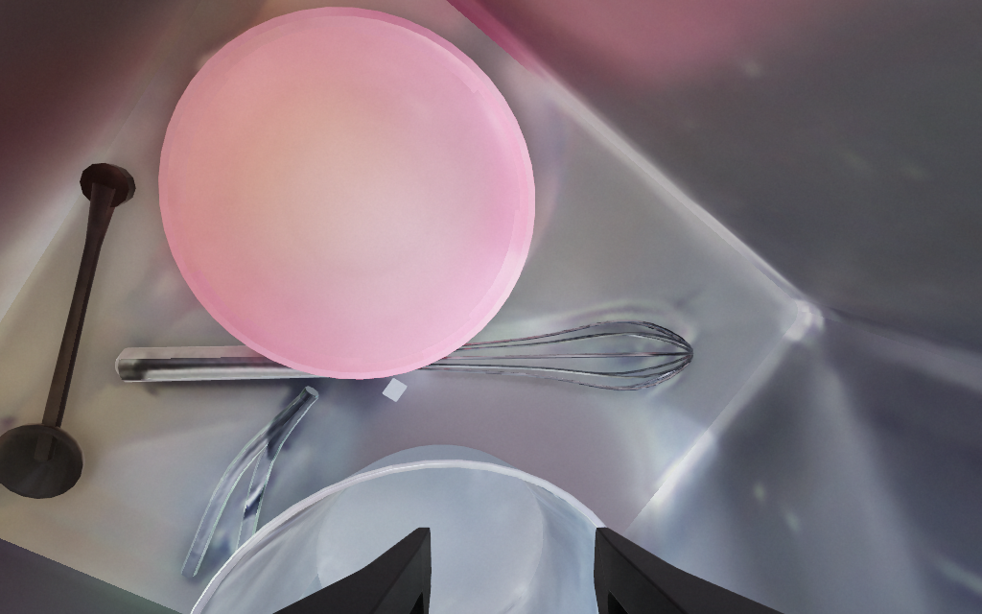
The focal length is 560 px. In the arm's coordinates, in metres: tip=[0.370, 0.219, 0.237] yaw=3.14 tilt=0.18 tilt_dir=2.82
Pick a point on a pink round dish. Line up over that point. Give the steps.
Pink round dish: pixel (336, 240)
Going straight down, the gripper lands at: (436, 306)
Offset right in the picture ≈ -0.058 m
Offset up in the picture ≈ 0.041 m
Picture right, in the arm's axes = (cos(yaw), sin(yaw)) = (cos(3.14), sin(3.14)) = (-1.000, 0.002)
Picture up, in the arm's axes = (-sin(yaw), cos(yaw)) = (-0.002, -1.000)
Move = offset right * picture right + offset up * picture up = -0.058 * (-1.000, 0.002) + 0.041 * (-0.002, -1.000) = (0.058, -0.041) m
Goal = tip + move = (0.370, 0.219) + (0.058, -0.041) = (0.428, 0.178) m
Distance to move = sqrt(0.058^2 + (-0.041)^2) = 0.071 m
Lined up already (within 0.02 m)? 0.071 >= 0.02, so no
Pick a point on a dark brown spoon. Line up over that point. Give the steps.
Dark brown spoon: pixel (39, 466)
Going straight down, the gripper lands at: (436, 306)
Offset right in the picture ≈ -0.241 m
Offset up in the picture ≈ -0.091 m
Picture right, in the arm's axes = (cos(yaw), sin(yaw)) = (cos(3.14), sin(3.14)) = (-1.000, 0.002)
Picture up, in the arm's axes = (-sin(yaw), cos(yaw)) = (-0.002, -1.000)
Move = offset right * picture right + offset up * picture up = -0.241 * (-1.000, 0.002) + (-0.091) * (-0.002, -1.000) = (0.241, 0.091) m
Goal = tip + move = (0.370, 0.219) + (0.241, 0.091) = (0.611, 0.310) m
Distance to move = sqrt(0.241^2 + 0.091^2) = 0.258 m
Lined up already (within 0.02 m)? 0.258 >= 0.02, so no
